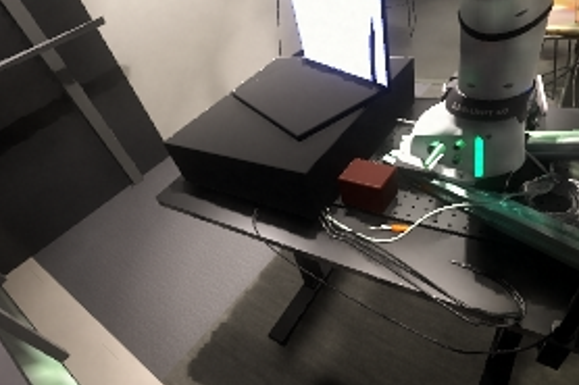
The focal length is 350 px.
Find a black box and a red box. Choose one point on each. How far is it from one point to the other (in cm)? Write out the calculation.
Black box: pixel (253, 159), depth ~ 69.6 cm
Red box: pixel (380, 180), depth ~ 64.7 cm
Difference in the image plane ~ 24.8 cm
Depth difference = 69.6 - 64.7 = 4.9 cm
Distance = sqrt(difference in the image plane**2 + depth difference**2) = sqrt(24.8**2 + 4.9**2) = 25.3 cm
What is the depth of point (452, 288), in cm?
55.3
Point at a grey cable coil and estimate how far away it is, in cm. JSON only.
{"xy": [567, 188], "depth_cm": 60.7}
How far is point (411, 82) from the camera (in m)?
0.872
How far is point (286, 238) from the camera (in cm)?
70.8
